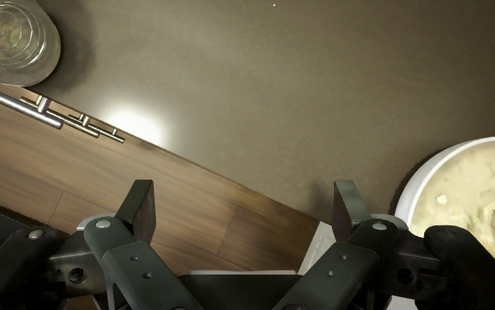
In the wrist cam view, is the white bowl at <409, 206> up or down from where the gripper points, and by how much?
(a) down by 8.0 centimetres
(b) up by 8.0 centimetres
(a) down by 8.0 centimetres
left shift needed to align gripper with the white bowl at <409, 206>?
(a) Yes
(b) No
(b) No
What offset, measured in the gripper's frame, separates the fingertips from pixel <435, 215>?
(a) left by 15.3 centimetres, down by 9.2 centimetres, forward by 16.2 centimetres
(b) right by 15.3 centimetres, down by 9.2 centimetres, forward by 16.2 centimetres
(c) left by 15.3 centimetres, up by 9.2 centimetres, forward by 16.2 centimetres
(d) right by 15.3 centimetres, up by 9.2 centimetres, forward by 16.2 centimetres
(b) right by 15.3 centimetres, down by 9.2 centimetres, forward by 16.2 centimetres
Left or right: which way must the jaws travel to line up with pixel <490, 73>?
(a) right
(b) left
(a) right
How far ahead of the fingertips, along the approach axis, is the white bowl at <409, 206>?
(a) 15.2 centimetres
(b) 7.8 centimetres
(a) 15.2 centimetres
